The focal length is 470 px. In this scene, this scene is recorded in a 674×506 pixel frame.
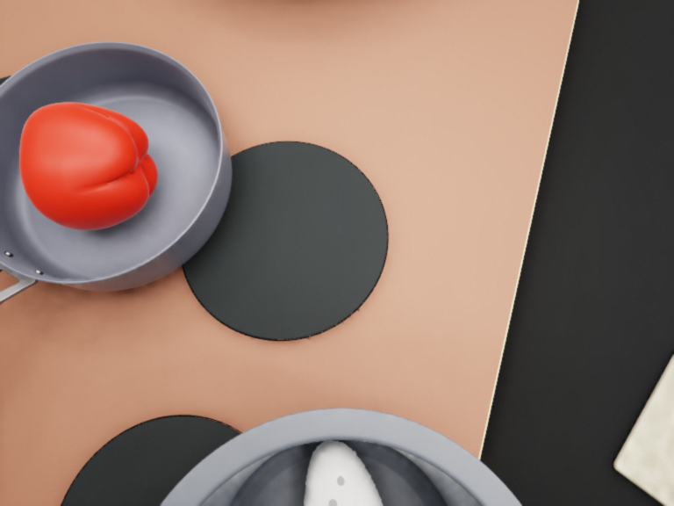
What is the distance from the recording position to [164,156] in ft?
0.813

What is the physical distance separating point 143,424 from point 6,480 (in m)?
0.065

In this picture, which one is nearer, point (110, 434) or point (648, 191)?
point (110, 434)

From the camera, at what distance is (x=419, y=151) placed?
9.88 inches

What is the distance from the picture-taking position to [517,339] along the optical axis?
23.4cm

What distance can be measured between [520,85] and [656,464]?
0.653 ft

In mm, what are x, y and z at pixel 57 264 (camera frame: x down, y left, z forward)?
(6, 137, 232)

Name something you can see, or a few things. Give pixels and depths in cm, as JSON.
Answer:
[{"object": "red vegetable", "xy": [116, 169], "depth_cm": 19.7}]

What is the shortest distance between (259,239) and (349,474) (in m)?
0.115

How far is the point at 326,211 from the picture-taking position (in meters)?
0.240

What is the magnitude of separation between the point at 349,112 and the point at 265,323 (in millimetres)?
122

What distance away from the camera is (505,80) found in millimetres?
262

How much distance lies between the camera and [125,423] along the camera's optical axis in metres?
0.216

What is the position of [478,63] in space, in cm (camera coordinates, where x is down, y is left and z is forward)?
(-10.6, -8.0, 26.5)

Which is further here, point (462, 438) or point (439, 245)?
point (439, 245)

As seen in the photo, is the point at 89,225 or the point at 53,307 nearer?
the point at 89,225

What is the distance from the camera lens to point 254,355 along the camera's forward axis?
0.224 m

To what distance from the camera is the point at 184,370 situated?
8.75 inches
